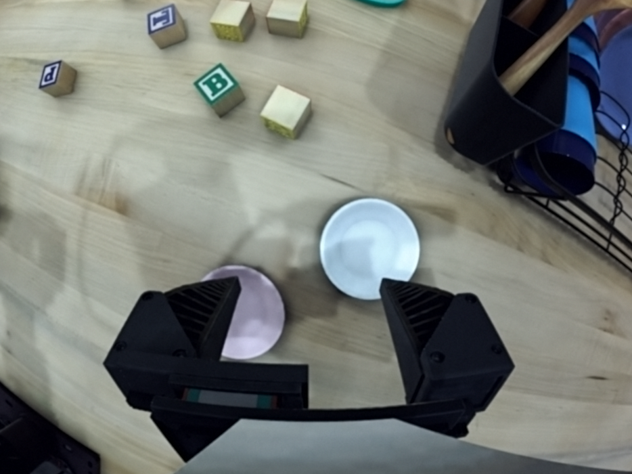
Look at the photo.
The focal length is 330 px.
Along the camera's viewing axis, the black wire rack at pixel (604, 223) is 6.9 inches out.
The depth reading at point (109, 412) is 10.4 inches.
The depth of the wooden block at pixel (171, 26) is 9.3 inches.
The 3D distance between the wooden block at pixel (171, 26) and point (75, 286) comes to 10.6 inches.
